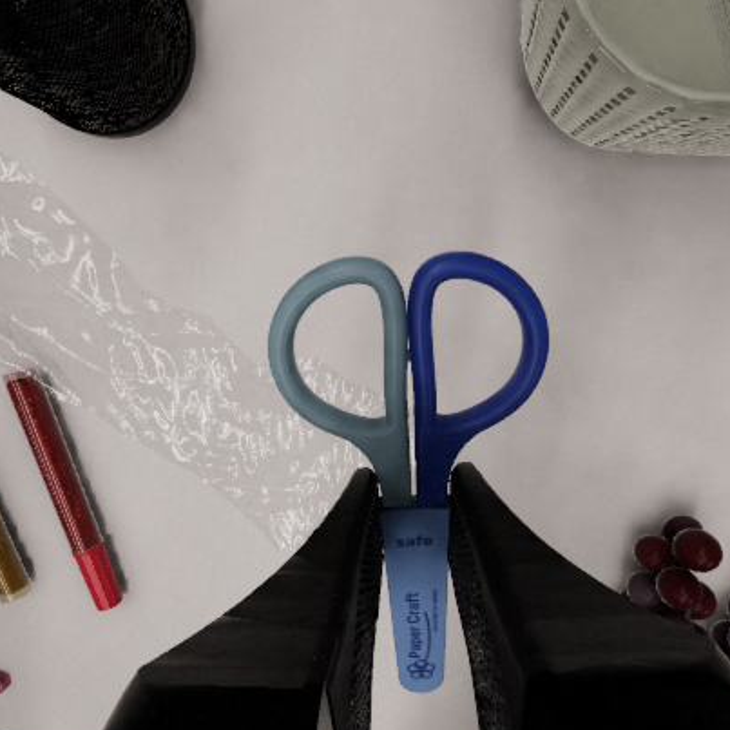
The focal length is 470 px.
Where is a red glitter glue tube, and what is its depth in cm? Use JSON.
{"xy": [40, 444], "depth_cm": 23.0}
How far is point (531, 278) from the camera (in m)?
0.228
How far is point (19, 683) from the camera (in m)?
0.281
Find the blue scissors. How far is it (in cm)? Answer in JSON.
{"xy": [379, 450], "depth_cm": 10.3}
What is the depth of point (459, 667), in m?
0.281
